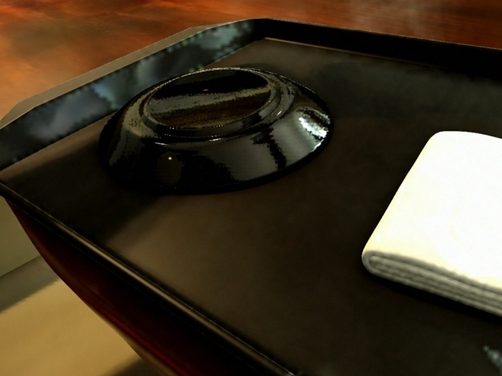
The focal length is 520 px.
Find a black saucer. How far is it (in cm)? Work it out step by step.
Pixel: (185, 132)
Opposite edges: (98, 146), (329, 111)
Size in pixels = √((329 − 98)² + (146 − 111)²) = 234 px
Actual size ≈ 14.9 cm
Depth = focal length × actual size ÷ size in pixels = 520 × 14.9 ÷ 234 = 33.1 cm
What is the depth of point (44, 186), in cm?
30.8
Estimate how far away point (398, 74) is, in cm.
38.6
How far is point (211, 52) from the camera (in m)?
0.455
